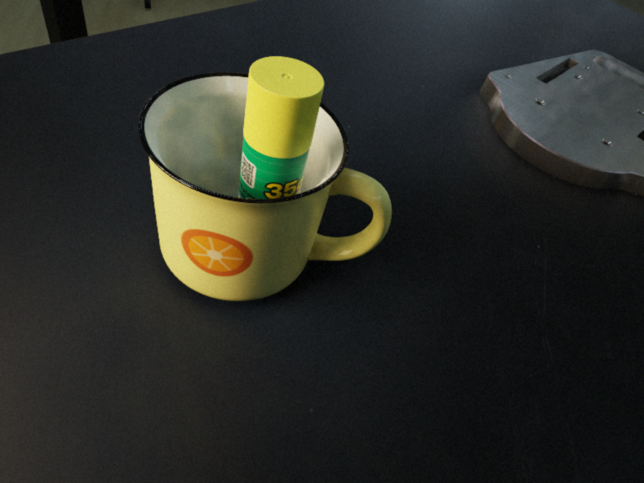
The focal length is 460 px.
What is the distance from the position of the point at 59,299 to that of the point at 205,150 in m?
0.109

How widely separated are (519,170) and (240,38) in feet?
0.949

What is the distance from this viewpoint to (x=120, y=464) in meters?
0.188

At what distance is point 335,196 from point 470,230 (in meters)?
0.100

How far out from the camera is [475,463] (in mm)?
219

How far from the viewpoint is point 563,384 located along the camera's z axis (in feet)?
0.847

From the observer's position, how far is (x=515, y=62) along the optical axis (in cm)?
54.0

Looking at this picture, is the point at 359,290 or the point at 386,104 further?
the point at 386,104

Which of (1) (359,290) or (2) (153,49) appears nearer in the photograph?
(1) (359,290)

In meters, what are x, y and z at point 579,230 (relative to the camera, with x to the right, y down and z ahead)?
(0.201, -0.009, 0.354)

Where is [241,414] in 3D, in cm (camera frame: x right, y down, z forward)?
(-3.7, 8.0, 21.1)

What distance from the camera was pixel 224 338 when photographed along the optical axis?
0.769 feet

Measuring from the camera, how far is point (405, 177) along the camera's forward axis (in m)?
0.353

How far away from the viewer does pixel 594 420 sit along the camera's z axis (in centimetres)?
24.7

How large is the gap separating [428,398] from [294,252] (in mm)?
103

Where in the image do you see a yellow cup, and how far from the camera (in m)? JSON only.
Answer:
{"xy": [234, 239], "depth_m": 0.202}

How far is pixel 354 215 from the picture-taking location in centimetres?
31.3

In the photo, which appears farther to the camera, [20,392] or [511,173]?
[511,173]
